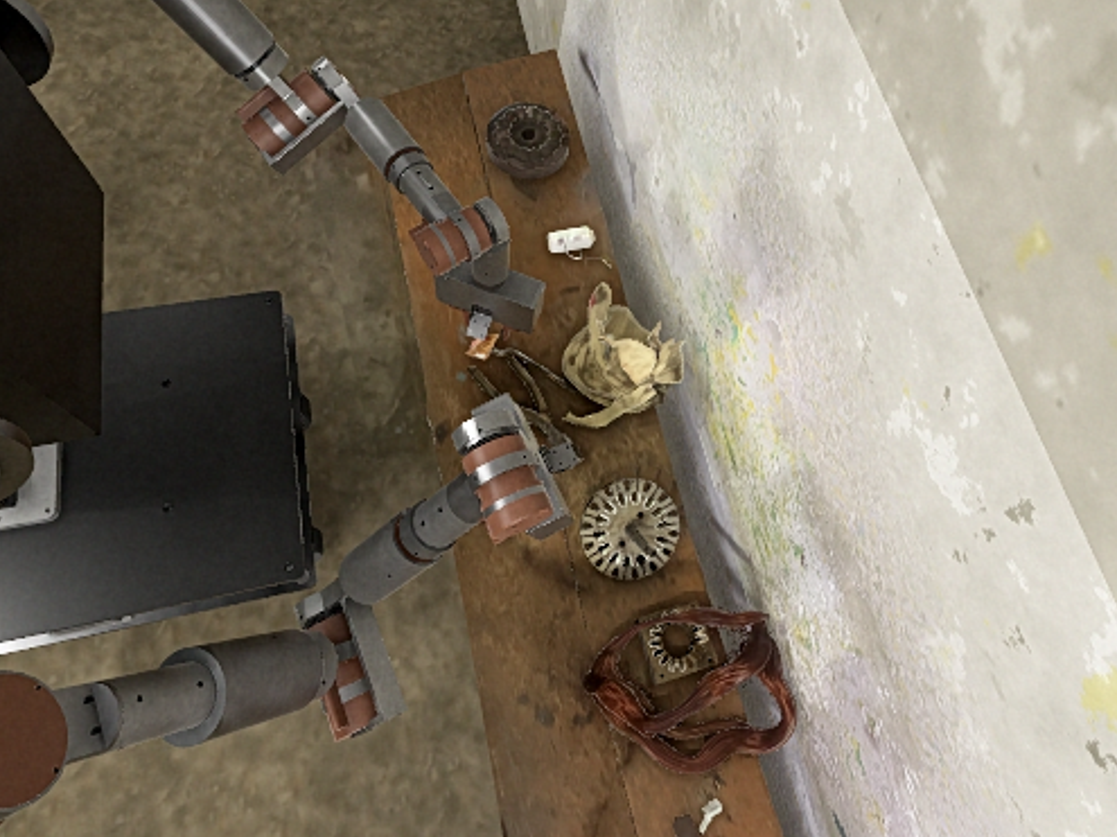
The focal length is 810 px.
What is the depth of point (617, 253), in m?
1.607
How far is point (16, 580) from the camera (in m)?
1.096
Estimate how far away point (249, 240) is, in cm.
177.5
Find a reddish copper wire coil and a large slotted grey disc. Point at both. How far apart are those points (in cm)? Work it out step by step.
Reddish copper wire coil: at (623, 698), depth ~ 102.9 cm
Large slotted grey disc: at (641, 544), depth ~ 102.9 cm
Gap across the image ~ 19.6 cm
Depth gap = 102.9 - 102.9 = 0.0 cm
Distance = sqrt(gap across the image**2 + depth gap**2) = sqrt(19.6**2 + 0.0**2) = 19.6 cm
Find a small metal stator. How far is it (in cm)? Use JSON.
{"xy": [693, 664], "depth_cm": 106.9}
